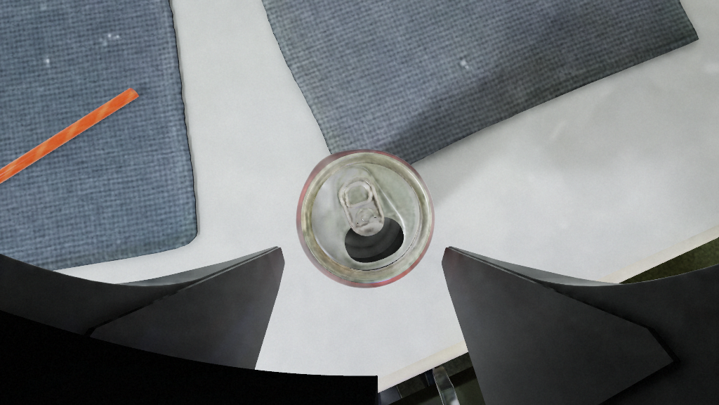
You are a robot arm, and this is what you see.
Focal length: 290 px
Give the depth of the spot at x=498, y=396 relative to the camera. 86 millimetres
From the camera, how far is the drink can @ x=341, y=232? 126 millimetres
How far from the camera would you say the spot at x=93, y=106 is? 244 millimetres
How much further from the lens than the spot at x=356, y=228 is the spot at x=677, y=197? 124 millimetres
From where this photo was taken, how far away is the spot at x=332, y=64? 249 millimetres
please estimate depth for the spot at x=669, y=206 248 millimetres
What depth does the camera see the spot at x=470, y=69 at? 250 millimetres
